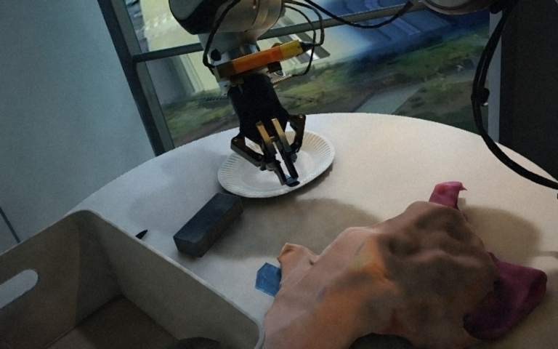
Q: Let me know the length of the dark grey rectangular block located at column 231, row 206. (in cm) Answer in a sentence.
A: Based on the photo, the length of the dark grey rectangular block located at column 231, row 206 is estimated at 13.3 cm.
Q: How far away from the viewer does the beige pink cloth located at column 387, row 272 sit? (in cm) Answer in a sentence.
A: The z-distance from the camera to the beige pink cloth located at column 387, row 272 is 62.6 cm.
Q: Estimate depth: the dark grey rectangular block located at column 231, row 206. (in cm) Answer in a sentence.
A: The camera sees the dark grey rectangular block located at column 231, row 206 at a depth of 90.5 cm.
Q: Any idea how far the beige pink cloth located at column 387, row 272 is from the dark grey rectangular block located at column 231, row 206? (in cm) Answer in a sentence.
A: distance from the beige pink cloth located at column 387, row 272 to the dark grey rectangular block located at column 231, row 206 is roughly 35.0 cm
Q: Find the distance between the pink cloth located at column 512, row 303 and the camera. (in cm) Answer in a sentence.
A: In this image, the depth of the pink cloth located at column 512, row 303 is roughly 65.6 cm.
